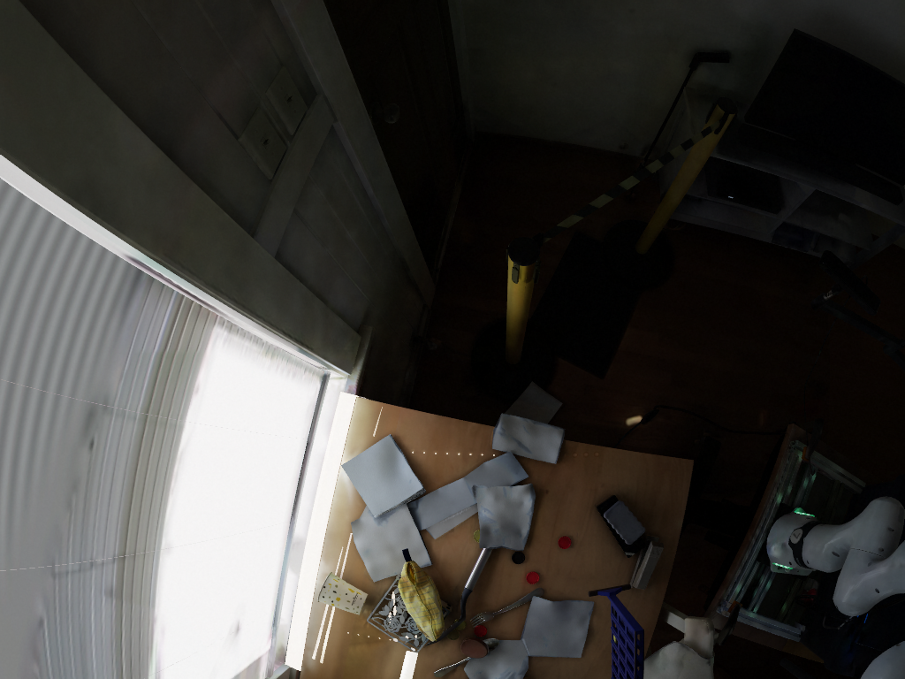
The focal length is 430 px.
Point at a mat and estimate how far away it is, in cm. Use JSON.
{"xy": [572, 308], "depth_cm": 183.1}
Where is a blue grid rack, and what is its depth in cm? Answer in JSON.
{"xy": [625, 659], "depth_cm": 61.3}
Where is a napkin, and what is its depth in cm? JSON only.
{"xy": [558, 639], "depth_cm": 84.8}
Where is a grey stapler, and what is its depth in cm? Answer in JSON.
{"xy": [646, 554], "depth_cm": 85.0}
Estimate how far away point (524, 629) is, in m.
0.866
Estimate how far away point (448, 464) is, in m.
1.007
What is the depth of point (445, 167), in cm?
179.7
